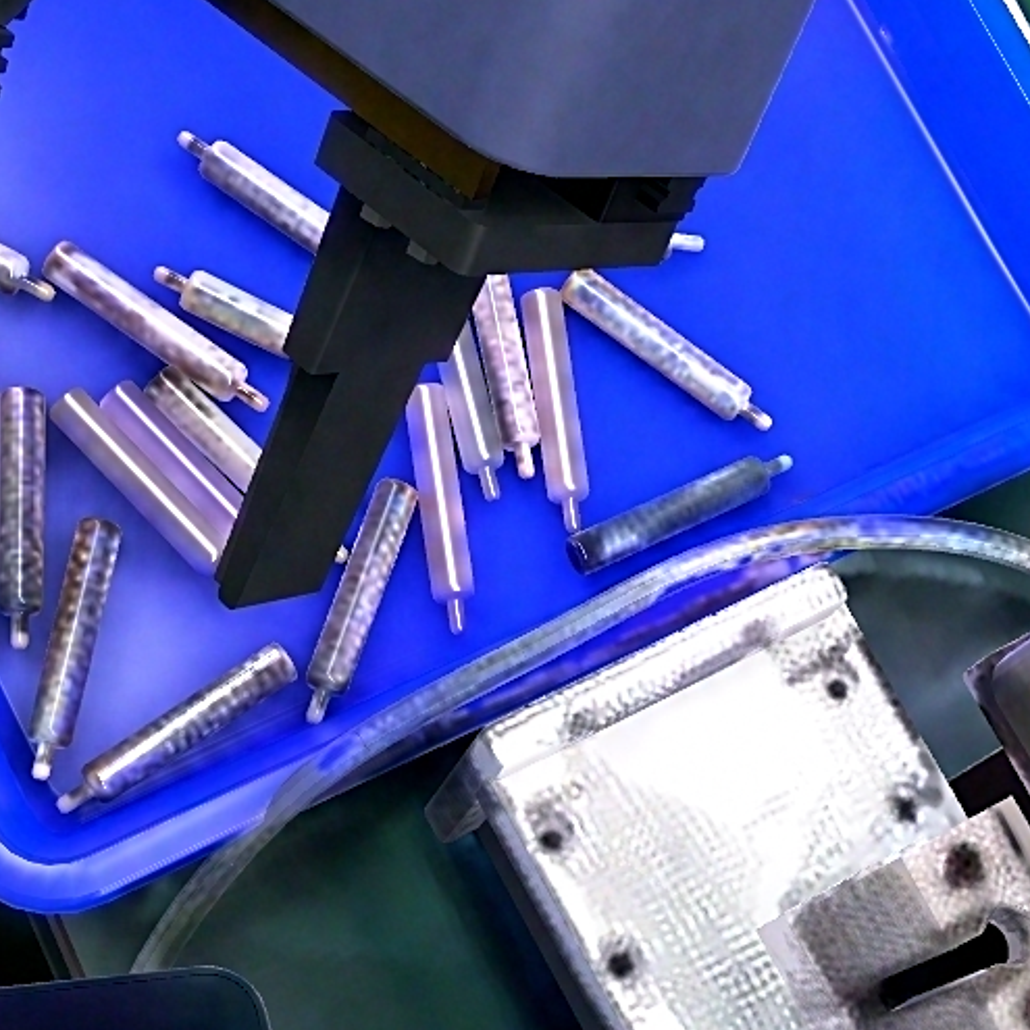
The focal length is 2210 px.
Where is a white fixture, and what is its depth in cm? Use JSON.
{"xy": [816, 1010], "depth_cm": 47.6}
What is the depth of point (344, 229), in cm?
25.7
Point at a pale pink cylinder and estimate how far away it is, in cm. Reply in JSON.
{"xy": [452, 587], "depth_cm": 54.6}
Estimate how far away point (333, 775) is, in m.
0.508
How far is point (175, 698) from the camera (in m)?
0.536
